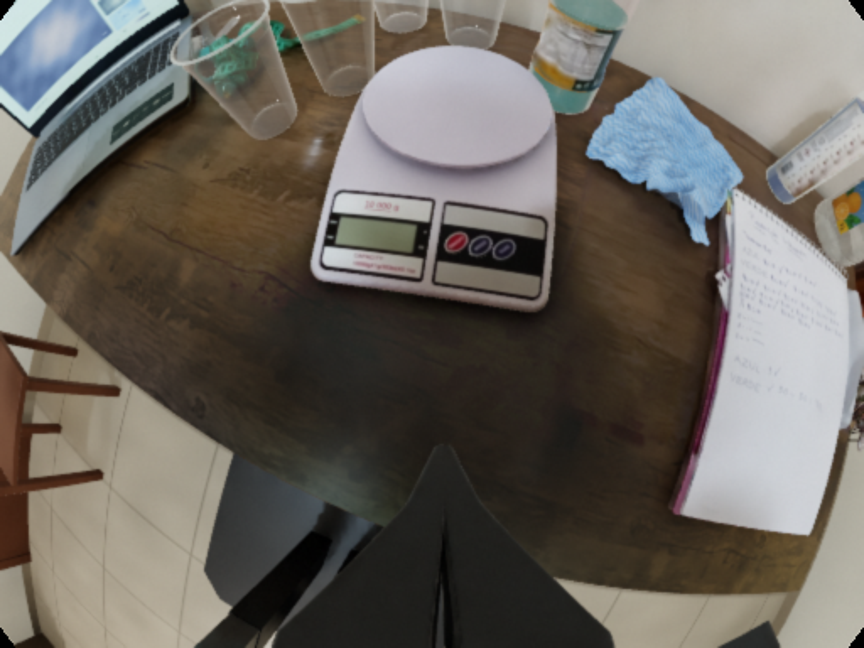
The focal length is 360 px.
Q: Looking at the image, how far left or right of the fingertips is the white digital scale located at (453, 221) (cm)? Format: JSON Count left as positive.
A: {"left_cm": -0.6}
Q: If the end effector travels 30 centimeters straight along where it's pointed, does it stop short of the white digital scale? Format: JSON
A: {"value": false}
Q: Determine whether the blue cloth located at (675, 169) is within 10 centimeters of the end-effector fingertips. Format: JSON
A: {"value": false}
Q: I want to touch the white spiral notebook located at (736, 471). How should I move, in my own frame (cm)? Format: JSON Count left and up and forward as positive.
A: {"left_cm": -22.0, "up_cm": -9.6, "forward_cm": 5.1}
